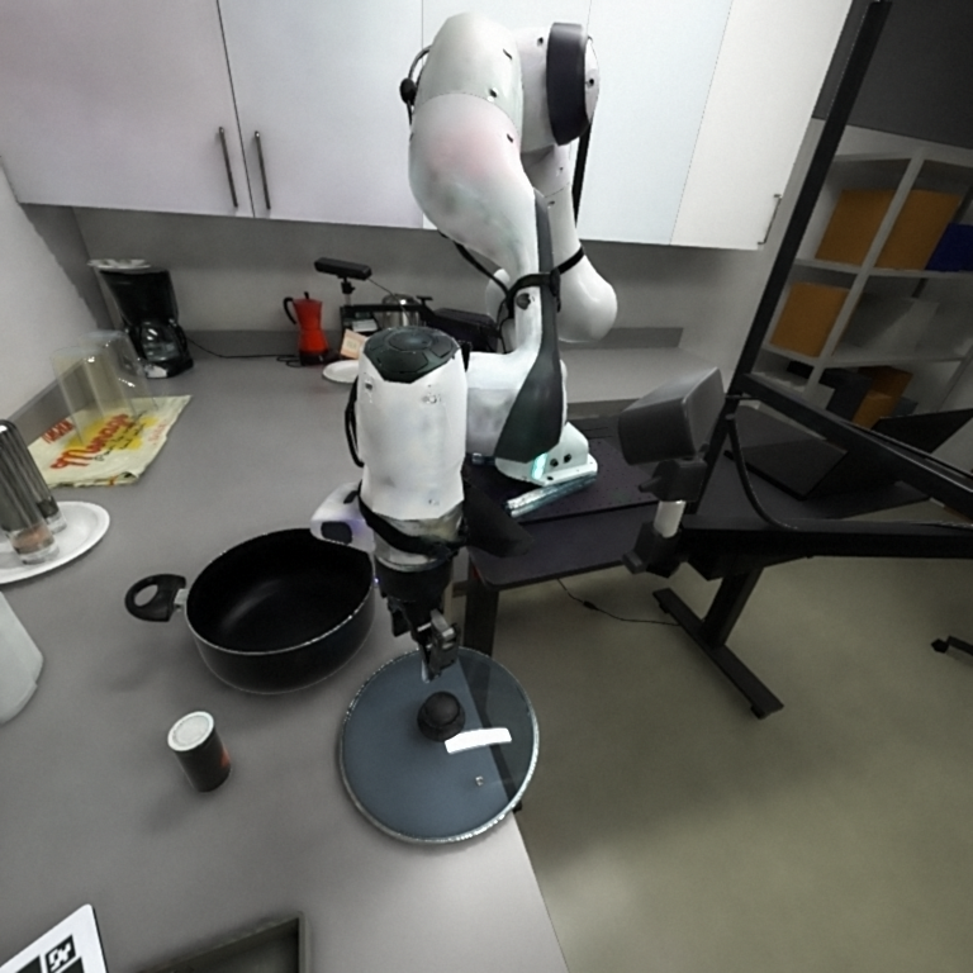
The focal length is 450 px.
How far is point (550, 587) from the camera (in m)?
2.107
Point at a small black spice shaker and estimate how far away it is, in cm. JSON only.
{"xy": [213, 760], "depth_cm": 48.4}
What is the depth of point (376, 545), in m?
0.380
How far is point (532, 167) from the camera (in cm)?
61.1
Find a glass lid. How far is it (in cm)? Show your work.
Pixel: (427, 732)
Edge pixels: (339, 745), (538, 745)
Apparent span = 538 - 339 = 199 px
Real span ≈ 24.1 cm
Depth = focal length * real span / apparent span = 450 * 24.1 / 199 = 54.5 cm
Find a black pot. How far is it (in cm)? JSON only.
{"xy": [290, 583], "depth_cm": 76.8}
